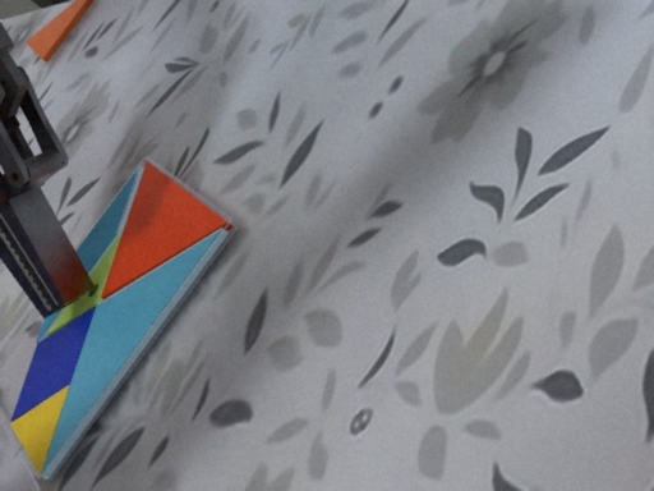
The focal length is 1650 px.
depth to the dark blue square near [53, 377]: 790 mm
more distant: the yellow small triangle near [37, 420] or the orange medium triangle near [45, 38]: The orange medium triangle
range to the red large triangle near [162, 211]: 806 mm
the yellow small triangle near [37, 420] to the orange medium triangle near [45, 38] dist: 458 mm
